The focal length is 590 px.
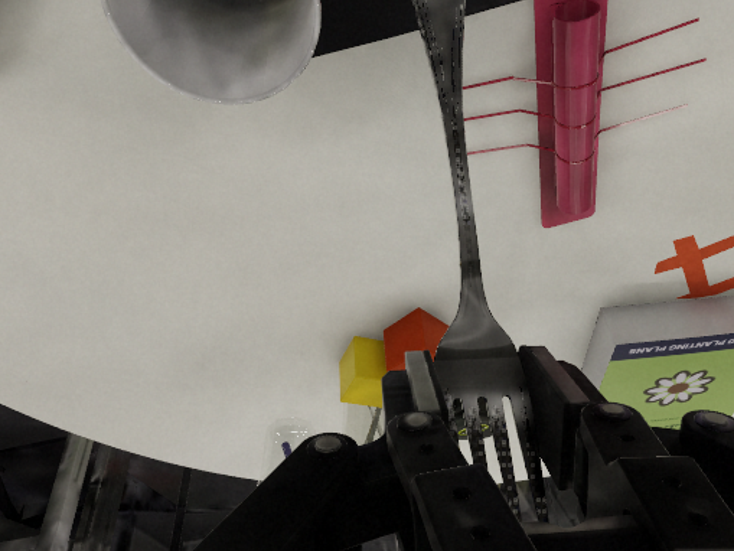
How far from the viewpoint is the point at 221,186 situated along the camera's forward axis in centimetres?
44.4

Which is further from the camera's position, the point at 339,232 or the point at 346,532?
the point at 339,232

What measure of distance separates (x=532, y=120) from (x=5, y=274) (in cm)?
44.2

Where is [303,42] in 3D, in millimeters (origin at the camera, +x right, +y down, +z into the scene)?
(-29, -107, 275)

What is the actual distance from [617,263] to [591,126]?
0.18 m

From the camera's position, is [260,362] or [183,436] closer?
[260,362]

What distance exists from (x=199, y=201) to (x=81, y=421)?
0.38m

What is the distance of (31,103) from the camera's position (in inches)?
15.30

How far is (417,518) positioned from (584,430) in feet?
0.13

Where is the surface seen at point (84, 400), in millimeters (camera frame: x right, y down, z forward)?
(-309, 137, 652)

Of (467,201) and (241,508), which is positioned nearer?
(241,508)

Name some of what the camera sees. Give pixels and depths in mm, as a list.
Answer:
- dark pink roll [574,3]: 349 mm
- silver fork [479,369]: 156 mm

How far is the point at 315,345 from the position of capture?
0.60 metres

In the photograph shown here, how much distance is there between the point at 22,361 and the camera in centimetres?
59.3

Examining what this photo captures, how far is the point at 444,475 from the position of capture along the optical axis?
9.1 centimetres

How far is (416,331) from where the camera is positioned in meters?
0.54

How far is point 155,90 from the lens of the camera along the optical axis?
385 mm

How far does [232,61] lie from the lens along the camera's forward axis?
0.30 meters
